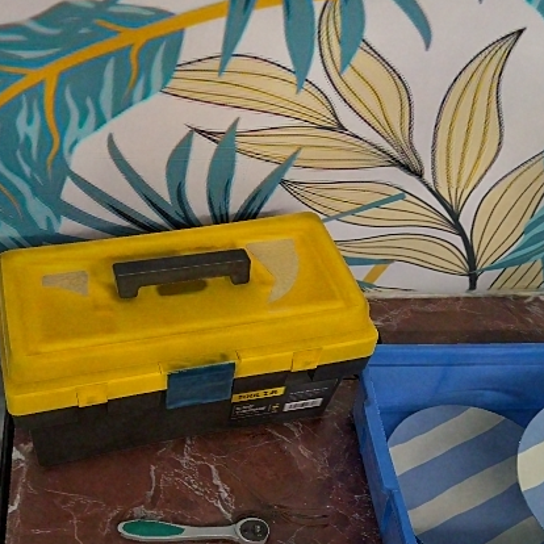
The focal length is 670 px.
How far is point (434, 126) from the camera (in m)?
0.733
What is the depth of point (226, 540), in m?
0.668
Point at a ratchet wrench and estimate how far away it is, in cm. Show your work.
Position in the image: (141, 528)
Edge pixels: (118, 532), (269, 532)
Size in the image = 269 − 118 = 151 px
Actual size ≈ 14.8 cm
Distance = focal length × actual size ÷ size in the image = 670 × 14.8 ÷ 151 = 65.7 cm
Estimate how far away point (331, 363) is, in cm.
65.1
